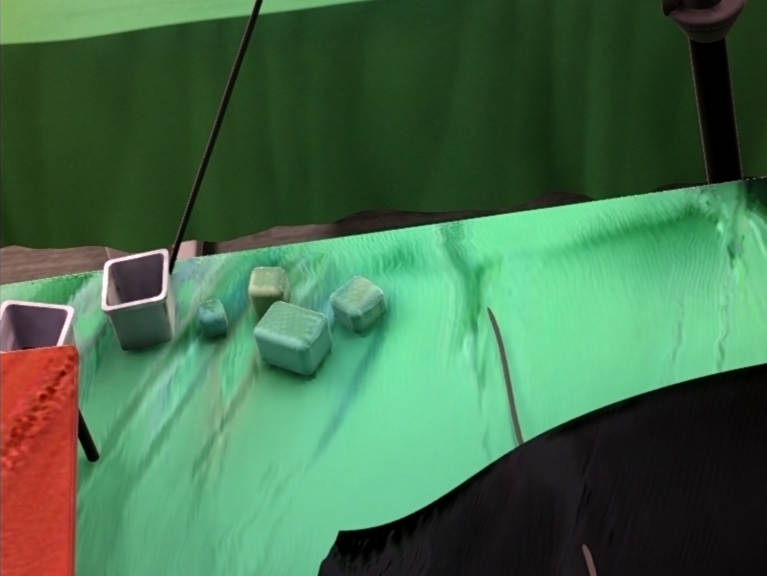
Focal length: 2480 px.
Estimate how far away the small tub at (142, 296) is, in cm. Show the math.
Real span ≈ 6.3 cm
Edge pixels: (131, 255), (143, 346)
Apparent span = sqrt((143 - 131)^2 + (346 - 255)^2) = 92 px
Distance from the camera = focal length * real span / apparent span = 2480 * 6.3 / 92 = 169.8 cm
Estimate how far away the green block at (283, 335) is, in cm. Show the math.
Real span ≈ 5.2 cm
Edge pixels: (256, 327), (329, 349)
Apparent span = sqrt((329 - 256)^2 + (349 - 327)^2) = 76 px
Distance from the camera = focal length * real span / apparent span = 2480 * 5.2 / 76 = 169.7 cm
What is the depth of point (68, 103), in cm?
213.8
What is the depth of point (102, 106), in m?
2.137
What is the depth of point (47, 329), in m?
1.696
